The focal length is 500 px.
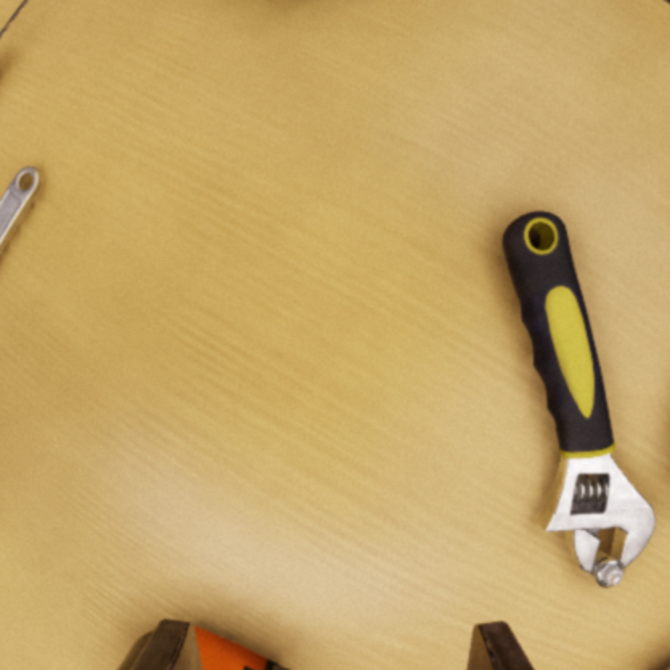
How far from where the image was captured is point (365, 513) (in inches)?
8.20

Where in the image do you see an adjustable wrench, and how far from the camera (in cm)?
(542,280), 17.9 cm

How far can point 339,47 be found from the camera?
0.20 metres

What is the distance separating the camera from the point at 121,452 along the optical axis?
218 mm

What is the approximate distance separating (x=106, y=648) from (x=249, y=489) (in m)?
0.14

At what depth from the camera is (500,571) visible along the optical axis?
0.668 feet

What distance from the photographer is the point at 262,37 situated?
20.5 centimetres

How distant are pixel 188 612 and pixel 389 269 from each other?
0.641ft

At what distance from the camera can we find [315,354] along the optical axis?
0.21 m

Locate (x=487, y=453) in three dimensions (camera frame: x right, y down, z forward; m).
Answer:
(0.065, 0.052, 0.203)

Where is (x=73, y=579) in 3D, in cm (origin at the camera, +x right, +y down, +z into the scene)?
(-14.3, 13.6, 22.4)

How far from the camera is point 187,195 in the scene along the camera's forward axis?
211mm

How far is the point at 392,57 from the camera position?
0.657ft

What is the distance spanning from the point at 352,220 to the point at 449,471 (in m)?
0.12

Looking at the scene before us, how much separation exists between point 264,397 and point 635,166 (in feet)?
0.66
